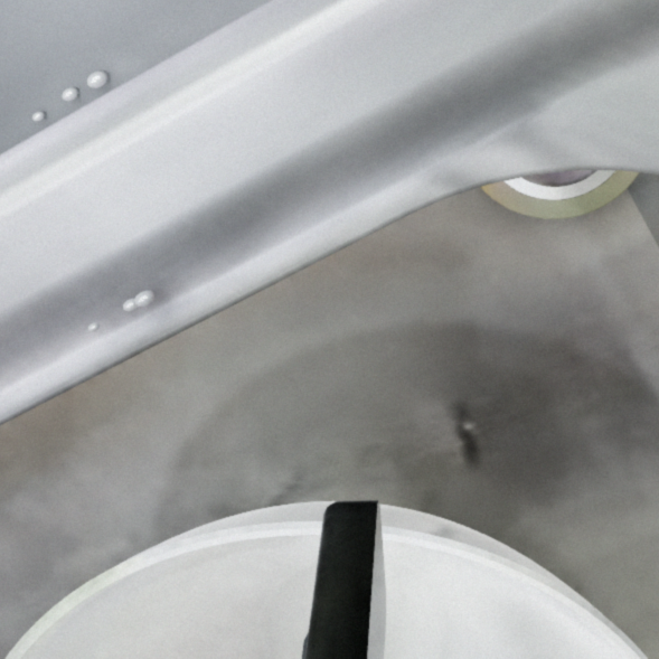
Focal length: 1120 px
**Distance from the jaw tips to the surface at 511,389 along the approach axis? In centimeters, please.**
The surface at 511,389 is 14.0 centimeters ahead.

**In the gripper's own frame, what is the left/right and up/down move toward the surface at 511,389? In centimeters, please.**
Aligning the claw with the surface at 511,389 in the tool frame takes 0.7 centimeters to the right and 7.4 centimeters down.

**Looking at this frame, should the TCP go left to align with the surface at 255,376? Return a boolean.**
True

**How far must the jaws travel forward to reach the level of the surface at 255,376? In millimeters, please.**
140 millimeters or so.

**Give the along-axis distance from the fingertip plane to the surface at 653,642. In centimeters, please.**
About 13.4 centimeters along the axis.

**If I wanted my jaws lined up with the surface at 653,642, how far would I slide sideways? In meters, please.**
Just about 0.052 meters to the right.

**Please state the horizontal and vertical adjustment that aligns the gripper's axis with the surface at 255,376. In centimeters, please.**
Go 6.3 centimeters to the left and 7.0 centimeters down.

